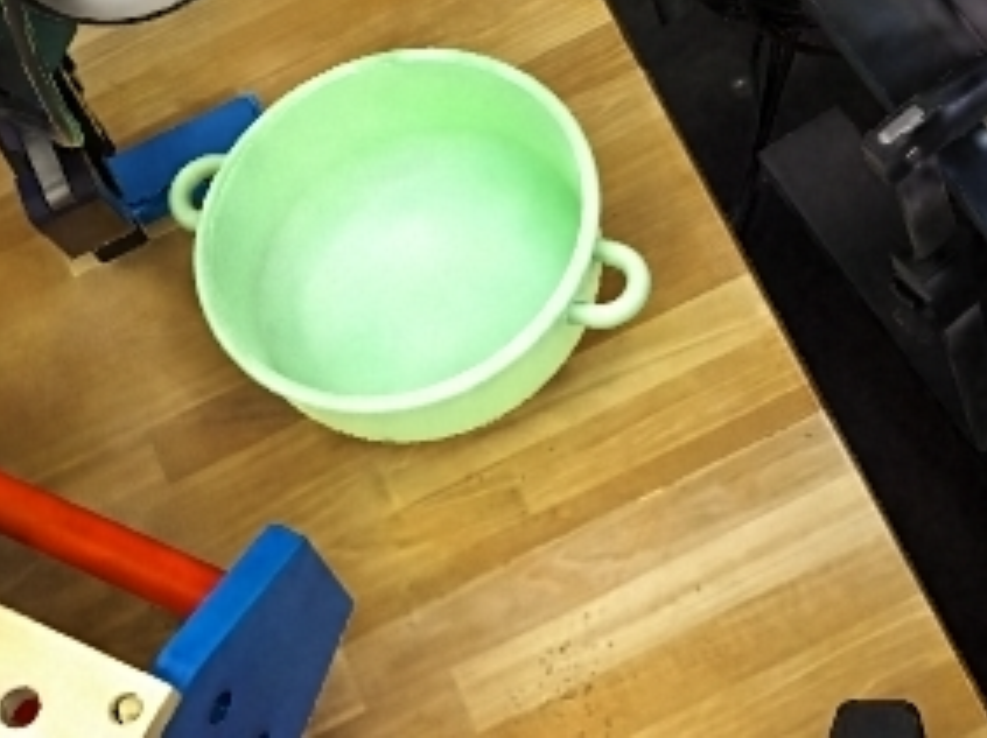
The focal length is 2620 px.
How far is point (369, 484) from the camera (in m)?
0.99
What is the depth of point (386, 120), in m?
1.04
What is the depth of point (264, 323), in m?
1.02
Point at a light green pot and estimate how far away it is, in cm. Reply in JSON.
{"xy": [421, 274], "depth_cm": 102.8}
